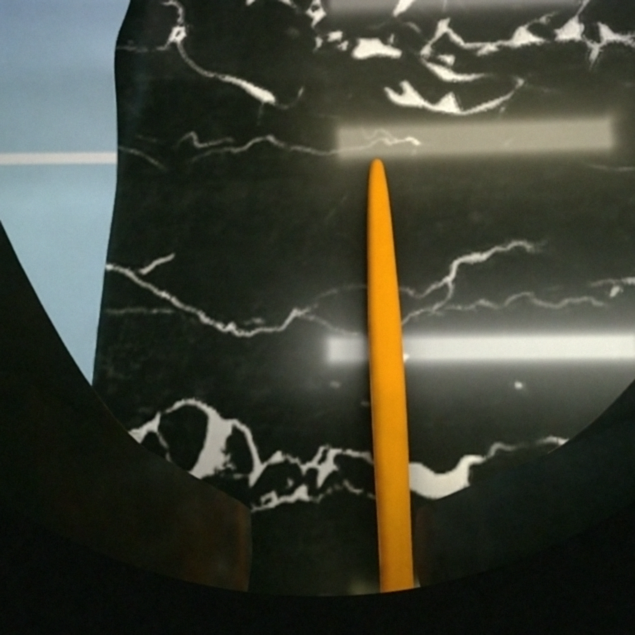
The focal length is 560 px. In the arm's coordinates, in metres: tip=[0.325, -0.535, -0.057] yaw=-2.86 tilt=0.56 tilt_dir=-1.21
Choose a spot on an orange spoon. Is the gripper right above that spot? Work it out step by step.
Orange spoon: at (400, 568)
Spot straight below the gripper: (335, 513)
Offset right in the image ≈ 0.015 m
Offset up in the image ≈ -0.010 m
Image right, in the arm's axes = (cos(yaw), sin(yaw)) = (cos(-2.86), sin(-2.86)) = (-0.961, -0.278)
Image up, in the arm's axes = (-sin(yaw), cos(yaw)) = (0.278, -0.961)
Move = offset right × image right + offset up × image up = 0.015 × (-0.961, -0.278) + (-0.010) × (0.278, -0.961) = (-0.017, 0.005) m
Goal = tip + move = (0.325, -0.535) + (-0.017, 0.005) = (0.308, -0.530) m
Distance to move = √((-0.017)² + 0.005²) = 0.018 m
Lined up (within 0.02 m)? 0.018 < 0.02, so yes
